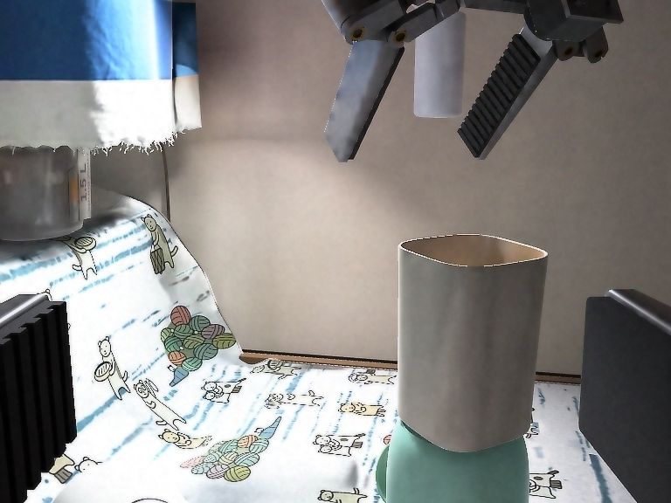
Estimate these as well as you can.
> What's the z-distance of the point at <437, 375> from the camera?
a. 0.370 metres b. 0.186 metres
a
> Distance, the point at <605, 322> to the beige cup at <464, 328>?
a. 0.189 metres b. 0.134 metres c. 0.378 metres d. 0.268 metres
d
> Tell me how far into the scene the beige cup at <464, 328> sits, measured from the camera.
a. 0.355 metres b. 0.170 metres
a
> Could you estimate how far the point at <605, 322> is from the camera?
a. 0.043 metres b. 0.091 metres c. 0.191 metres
b
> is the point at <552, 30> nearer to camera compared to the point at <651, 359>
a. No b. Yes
a
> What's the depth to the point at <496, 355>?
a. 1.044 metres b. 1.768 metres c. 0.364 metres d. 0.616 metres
c
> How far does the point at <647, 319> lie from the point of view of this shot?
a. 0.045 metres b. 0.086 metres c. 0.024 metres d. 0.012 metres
b
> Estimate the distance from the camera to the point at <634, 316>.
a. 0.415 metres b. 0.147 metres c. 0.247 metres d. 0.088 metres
d
